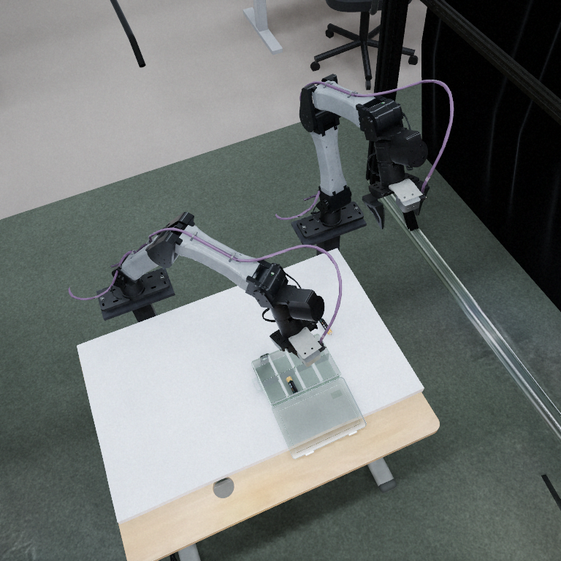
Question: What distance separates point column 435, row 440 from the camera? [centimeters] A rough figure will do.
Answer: 203

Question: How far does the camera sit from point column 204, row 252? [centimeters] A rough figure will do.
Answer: 120

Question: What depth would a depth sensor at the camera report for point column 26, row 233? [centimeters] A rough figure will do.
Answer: 273

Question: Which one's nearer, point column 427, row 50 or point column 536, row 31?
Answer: point column 536, row 31

